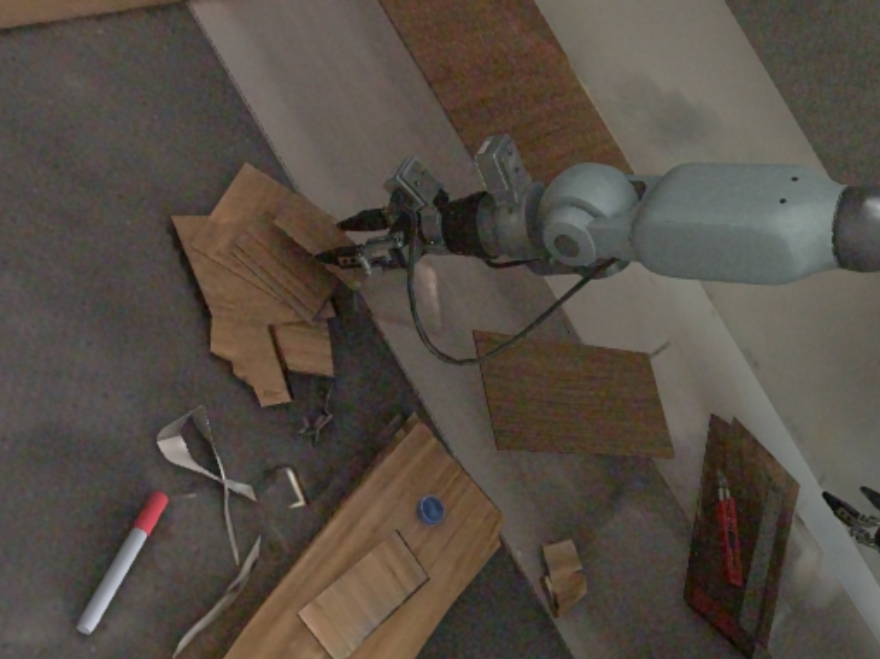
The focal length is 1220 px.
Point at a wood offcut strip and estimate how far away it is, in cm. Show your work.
Pixel: (364, 602)
Edge pixels: (345, 571), (386, 620)
Span in the image = sqrt((386 - 345)**2 + (620 - 571)**2) = 64 px
Physical span ~ 6.4 cm
Distance = focal length * physical span / span in the image = 1220 * 6.4 / 64 = 122.0 cm
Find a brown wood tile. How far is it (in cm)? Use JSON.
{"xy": [611, 404], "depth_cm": 160.5}
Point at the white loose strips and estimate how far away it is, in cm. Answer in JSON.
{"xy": [171, 445], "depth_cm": 114.5}
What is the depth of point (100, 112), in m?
1.269
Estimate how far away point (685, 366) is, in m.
1.748
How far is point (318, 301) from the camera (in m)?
1.326
